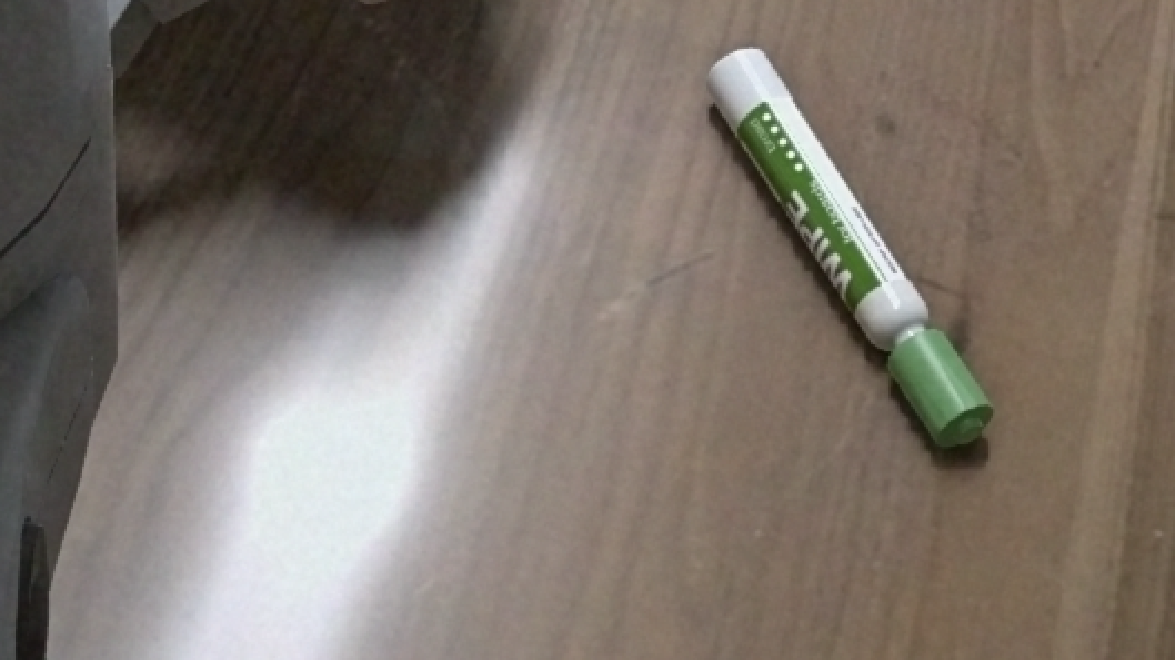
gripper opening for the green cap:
1.6 cm
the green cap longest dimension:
3.0 cm
